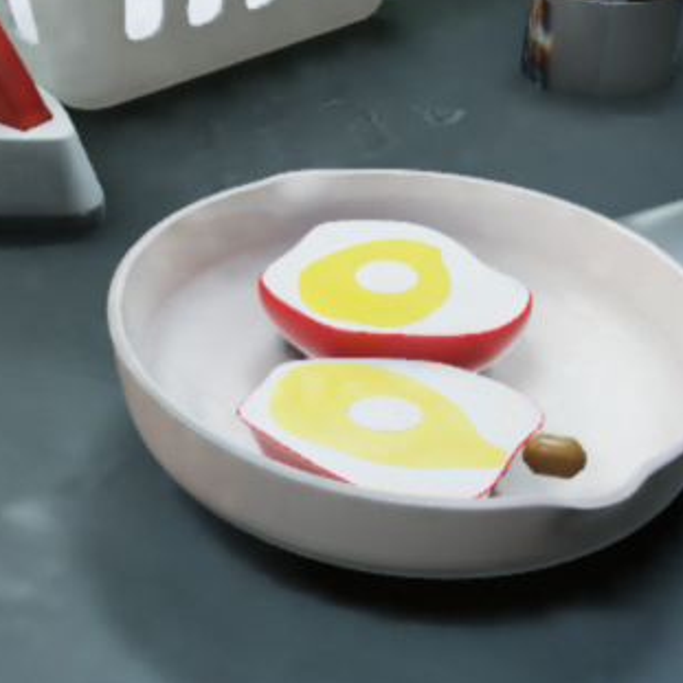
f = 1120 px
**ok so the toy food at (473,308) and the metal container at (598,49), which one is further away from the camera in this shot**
The metal container

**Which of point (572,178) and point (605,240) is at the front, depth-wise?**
Point (605,240)

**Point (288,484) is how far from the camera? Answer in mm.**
168 mm

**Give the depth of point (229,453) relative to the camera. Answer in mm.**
171 mm

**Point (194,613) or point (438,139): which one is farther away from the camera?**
Point (438,139)

